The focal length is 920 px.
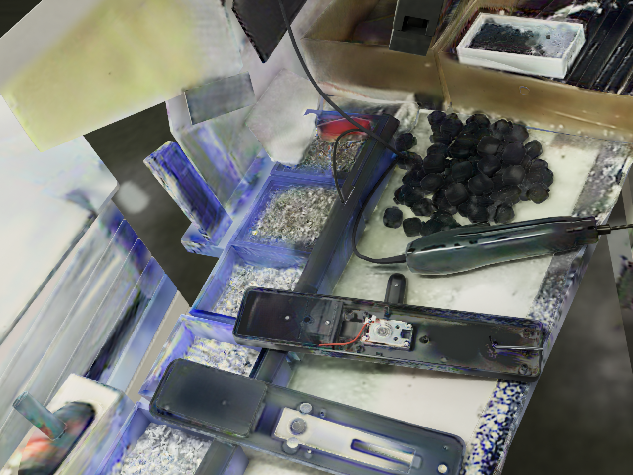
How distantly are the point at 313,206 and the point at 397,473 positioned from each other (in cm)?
38.5

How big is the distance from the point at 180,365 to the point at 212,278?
167 mm

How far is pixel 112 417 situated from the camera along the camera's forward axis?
1121 mm

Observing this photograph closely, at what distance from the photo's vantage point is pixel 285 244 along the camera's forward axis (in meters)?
1.18

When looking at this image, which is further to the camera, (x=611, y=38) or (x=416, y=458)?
(x=611, y=38)

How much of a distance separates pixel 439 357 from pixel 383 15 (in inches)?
28.64

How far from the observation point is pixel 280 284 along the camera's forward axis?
1.17 meters

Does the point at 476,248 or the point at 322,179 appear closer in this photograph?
the point at 476,248

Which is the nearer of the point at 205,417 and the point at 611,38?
the point at 205,417

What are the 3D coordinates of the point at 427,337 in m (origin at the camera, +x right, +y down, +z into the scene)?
(0.125, 0.113, 1.037)

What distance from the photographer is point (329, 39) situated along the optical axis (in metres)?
1.48

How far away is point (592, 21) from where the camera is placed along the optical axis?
4.077 ft

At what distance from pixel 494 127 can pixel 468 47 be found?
0.382ft

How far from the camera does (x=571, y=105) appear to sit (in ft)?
3.86

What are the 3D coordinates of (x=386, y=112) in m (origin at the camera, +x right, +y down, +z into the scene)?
(0.104, -0.185, 1.356)

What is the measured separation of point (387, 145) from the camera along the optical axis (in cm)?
122.5

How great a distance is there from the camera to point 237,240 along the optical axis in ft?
3.97
